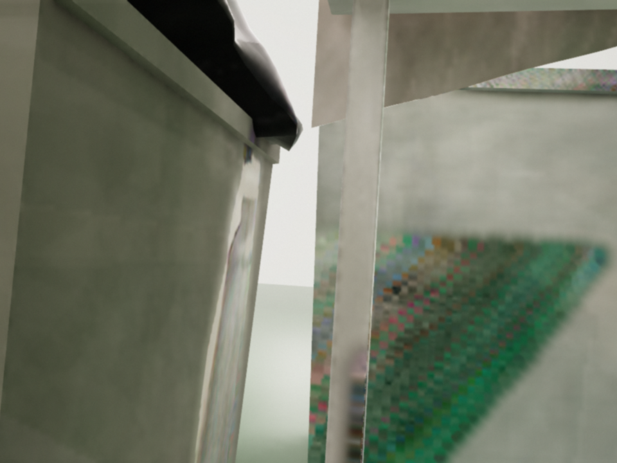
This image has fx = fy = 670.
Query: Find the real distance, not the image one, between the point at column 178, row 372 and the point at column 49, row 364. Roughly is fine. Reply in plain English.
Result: Best guess: 26 cm.
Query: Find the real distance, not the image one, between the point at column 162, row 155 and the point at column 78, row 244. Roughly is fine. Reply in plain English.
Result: Best guess: 15 cm.
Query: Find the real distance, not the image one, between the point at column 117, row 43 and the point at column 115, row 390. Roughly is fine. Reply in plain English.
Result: Best guess: 26 cm.
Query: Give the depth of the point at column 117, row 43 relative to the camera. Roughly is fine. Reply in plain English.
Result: The point at column 117, row 43 sits about 45 cm away.
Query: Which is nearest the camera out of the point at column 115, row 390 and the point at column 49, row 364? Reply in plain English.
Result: Going with the point at column 49, row 364.
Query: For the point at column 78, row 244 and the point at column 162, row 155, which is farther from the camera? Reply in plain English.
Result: The point at column 162, row 155 is deeper.
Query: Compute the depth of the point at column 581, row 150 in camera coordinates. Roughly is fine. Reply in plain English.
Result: Estimated at 87 cm.
